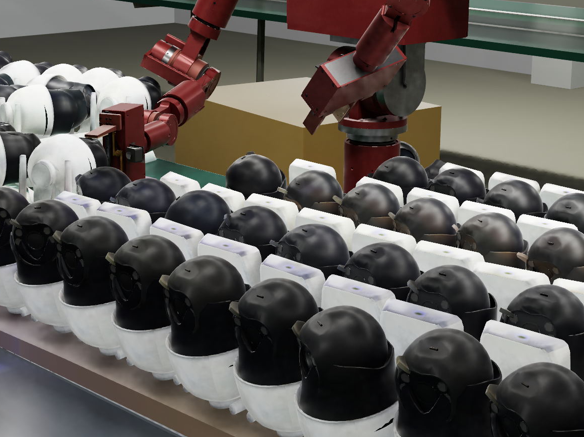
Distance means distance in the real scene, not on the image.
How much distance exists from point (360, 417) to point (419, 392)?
0.077m

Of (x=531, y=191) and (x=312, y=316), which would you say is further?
(x=531, y=191)

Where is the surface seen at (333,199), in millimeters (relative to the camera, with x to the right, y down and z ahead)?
(57, -26, 1868)

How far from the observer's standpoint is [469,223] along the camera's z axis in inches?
65.49

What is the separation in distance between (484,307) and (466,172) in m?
0.606

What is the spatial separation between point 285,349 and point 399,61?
0.776 m

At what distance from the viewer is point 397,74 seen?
2326 millimetres

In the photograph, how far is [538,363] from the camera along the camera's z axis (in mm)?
1087

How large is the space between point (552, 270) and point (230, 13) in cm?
126.5

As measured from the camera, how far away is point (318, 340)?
1194 mm

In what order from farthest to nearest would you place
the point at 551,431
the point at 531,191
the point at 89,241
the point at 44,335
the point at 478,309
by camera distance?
the point at 531,191
the point at 44,335
the point at 89,241
the point at 478,309
the point at 551,431

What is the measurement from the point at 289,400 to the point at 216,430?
12.3 cm

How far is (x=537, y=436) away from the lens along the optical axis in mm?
1052

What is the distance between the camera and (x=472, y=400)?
1.132 m

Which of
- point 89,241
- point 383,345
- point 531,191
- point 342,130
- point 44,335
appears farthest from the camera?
point 342,130

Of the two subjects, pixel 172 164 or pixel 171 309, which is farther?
pixel 172 164

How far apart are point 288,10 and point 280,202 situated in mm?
779

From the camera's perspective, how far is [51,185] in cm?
207.4

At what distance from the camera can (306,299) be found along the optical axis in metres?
1.286

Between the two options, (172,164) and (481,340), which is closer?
(481,340)

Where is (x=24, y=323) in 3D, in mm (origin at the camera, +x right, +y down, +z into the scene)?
(-333, 131, 1690)

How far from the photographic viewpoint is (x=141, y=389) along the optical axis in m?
1.472

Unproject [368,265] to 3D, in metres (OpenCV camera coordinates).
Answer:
(0.079, 0.049, 1.405)
